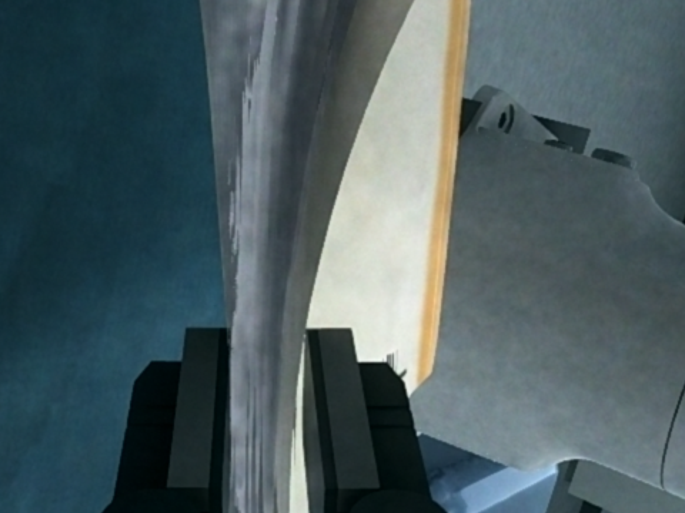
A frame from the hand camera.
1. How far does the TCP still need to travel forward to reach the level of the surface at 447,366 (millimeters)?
About 246 millimeters
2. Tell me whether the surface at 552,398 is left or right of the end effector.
Right
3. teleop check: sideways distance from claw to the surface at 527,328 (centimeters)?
11.4 centimeters to the right
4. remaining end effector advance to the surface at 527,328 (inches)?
About 9.2 inches
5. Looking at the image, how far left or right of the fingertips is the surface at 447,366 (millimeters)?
85 millimeters to the right
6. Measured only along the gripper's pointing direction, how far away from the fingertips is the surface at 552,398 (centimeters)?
About 21.9 centimeters
